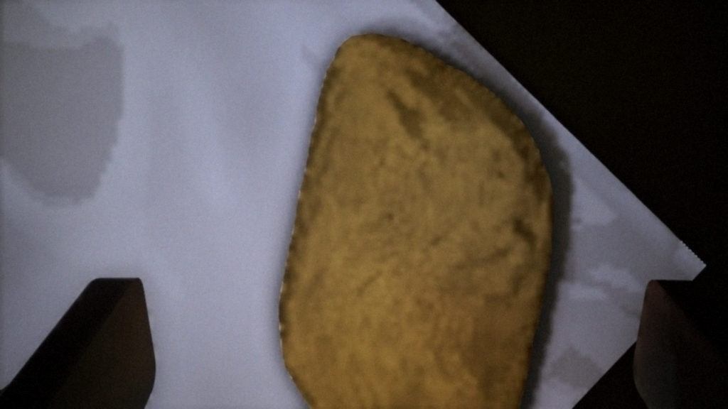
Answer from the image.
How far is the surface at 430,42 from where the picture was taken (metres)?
0.158 metres

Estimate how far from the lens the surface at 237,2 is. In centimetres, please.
15.8 centimetres

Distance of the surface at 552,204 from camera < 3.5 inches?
no

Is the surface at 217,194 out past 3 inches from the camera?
yes

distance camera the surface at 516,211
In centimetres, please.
15.0 centimetres

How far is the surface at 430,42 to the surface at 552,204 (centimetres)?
5.0 centimetres

